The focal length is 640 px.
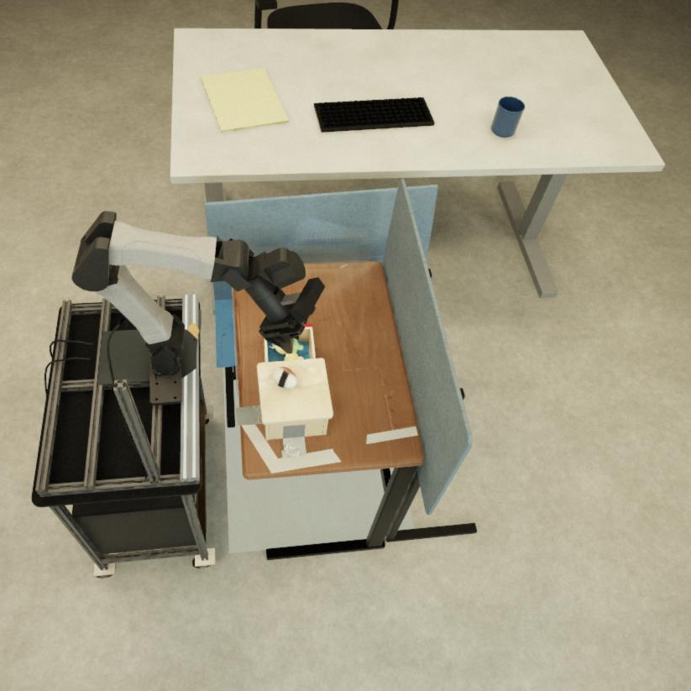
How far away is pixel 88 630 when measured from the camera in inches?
69.26

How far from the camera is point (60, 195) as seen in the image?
2.673 m

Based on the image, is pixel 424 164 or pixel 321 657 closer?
pixel 321 657

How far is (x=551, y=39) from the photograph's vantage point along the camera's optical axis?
7.710ft

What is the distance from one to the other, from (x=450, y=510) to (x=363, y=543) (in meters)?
0.311

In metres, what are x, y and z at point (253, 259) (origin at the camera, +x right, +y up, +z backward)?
(-0.175, 0.164, -1.203)

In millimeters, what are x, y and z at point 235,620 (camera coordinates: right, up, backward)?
(-313, -782, -1810)

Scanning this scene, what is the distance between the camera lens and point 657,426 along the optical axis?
2311mm

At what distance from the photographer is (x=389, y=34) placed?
2.277m

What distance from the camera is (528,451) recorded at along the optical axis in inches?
86.79

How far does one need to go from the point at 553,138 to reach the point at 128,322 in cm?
140.7

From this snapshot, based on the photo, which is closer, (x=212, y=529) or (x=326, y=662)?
(x=326, y=662)

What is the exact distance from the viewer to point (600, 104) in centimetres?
214.8

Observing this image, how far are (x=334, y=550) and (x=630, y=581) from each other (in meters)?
0.918

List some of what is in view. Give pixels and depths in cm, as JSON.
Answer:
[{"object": "keyboard", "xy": [369, 116], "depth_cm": 197.9}, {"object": "blue cylindrical container", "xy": [510, 107], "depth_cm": 199.1}, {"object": "wooden drawer cabinet", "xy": [311, 402], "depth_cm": 136.0}]

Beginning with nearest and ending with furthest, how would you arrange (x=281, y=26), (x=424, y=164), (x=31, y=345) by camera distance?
1. (x=424, y=164)
2. (x=31, y=345)
3. (x=281, y=26)

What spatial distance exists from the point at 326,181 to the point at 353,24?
2.177 ft

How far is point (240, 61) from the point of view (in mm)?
2103
